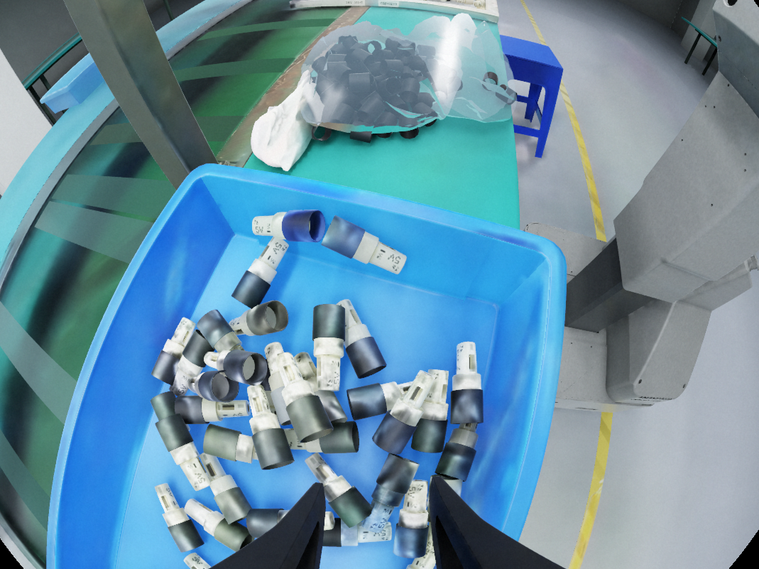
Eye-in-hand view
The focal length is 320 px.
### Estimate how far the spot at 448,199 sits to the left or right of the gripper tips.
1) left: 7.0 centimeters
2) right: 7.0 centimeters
2

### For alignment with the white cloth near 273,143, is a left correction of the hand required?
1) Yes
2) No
1

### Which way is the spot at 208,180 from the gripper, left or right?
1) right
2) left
2

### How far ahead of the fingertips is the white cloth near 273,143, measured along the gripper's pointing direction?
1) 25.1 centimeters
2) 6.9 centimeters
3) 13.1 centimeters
1

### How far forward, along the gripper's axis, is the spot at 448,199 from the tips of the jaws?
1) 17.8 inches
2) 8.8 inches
2

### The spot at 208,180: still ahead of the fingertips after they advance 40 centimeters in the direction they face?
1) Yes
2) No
2

